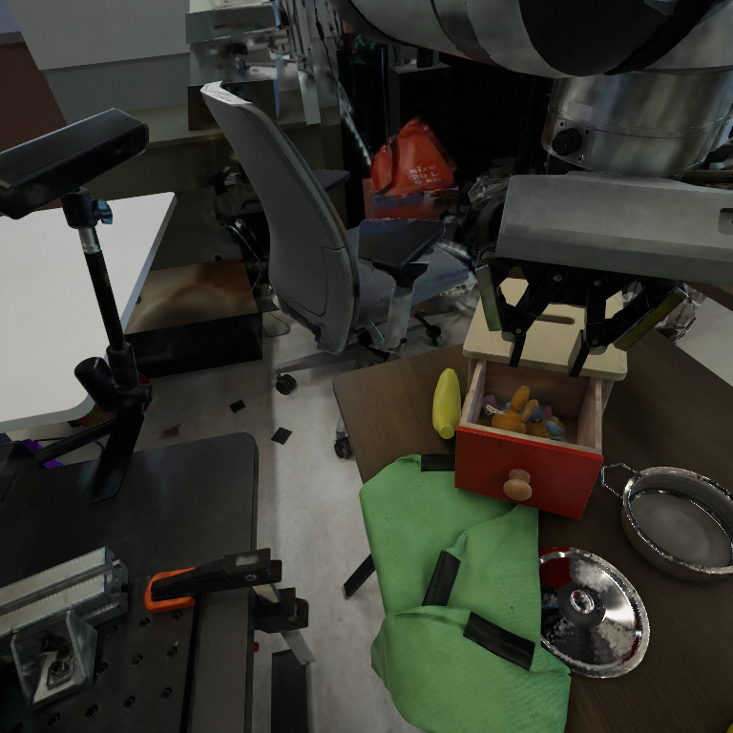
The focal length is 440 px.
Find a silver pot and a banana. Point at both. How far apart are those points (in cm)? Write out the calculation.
Silver pot: at (664, 501), depth ≈ 41.8 cm
Banana: at (451, 413), depth ≈ 49.0 cm
Difference across the image ≈ 20.2 cm
Depth difference = 49.0 − 41.8 = 7.2 cm
Distance = √(difference across the image² + depth difference²) = √(20.2² + 7.2²) = 21.4 cm
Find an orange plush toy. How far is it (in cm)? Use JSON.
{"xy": [511, 424], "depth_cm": 41.4}
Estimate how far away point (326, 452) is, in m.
1.377
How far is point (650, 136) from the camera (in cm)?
21.3
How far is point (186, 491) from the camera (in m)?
0.448
